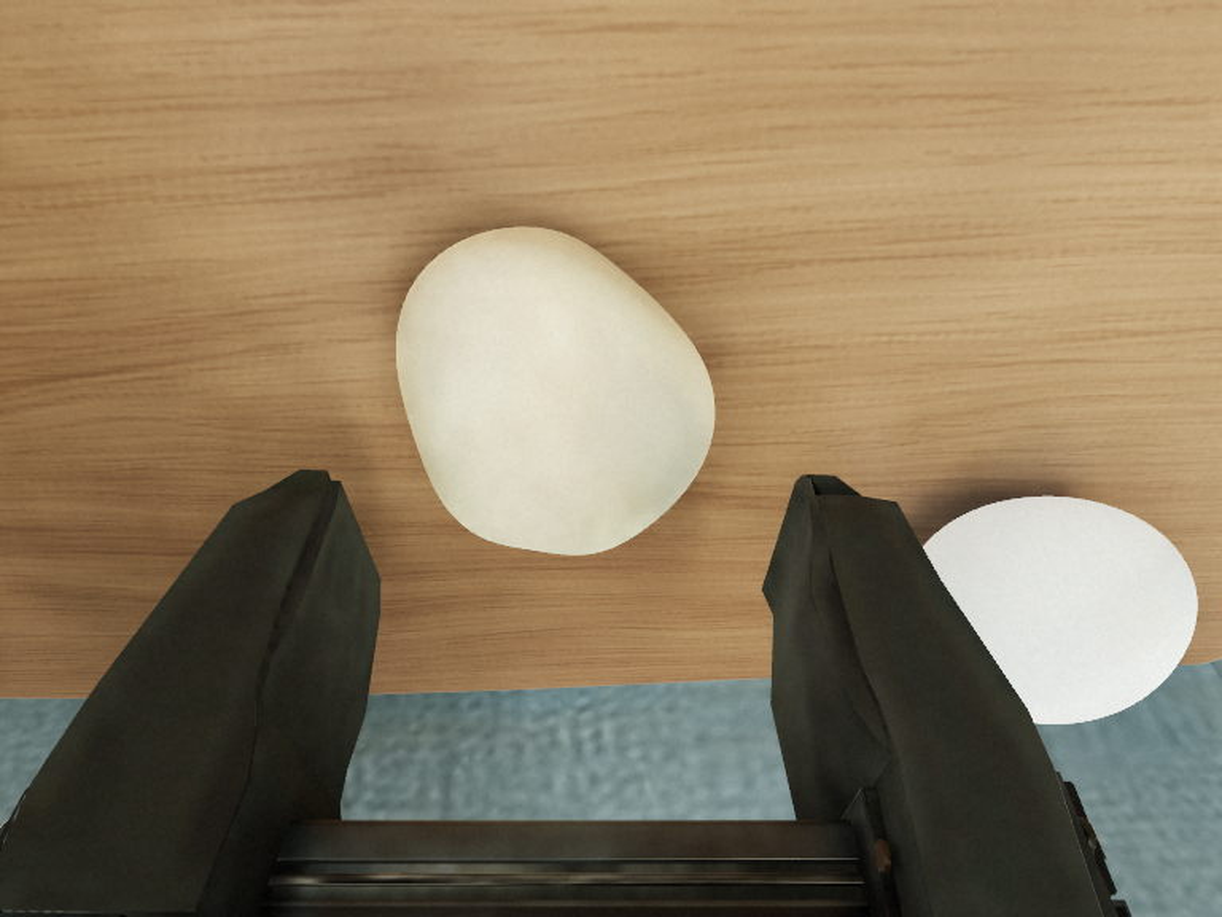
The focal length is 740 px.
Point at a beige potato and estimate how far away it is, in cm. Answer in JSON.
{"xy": [587, 417], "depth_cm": 8.8}
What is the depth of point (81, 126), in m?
0.094
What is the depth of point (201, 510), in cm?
14.8
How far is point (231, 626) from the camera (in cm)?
7.0
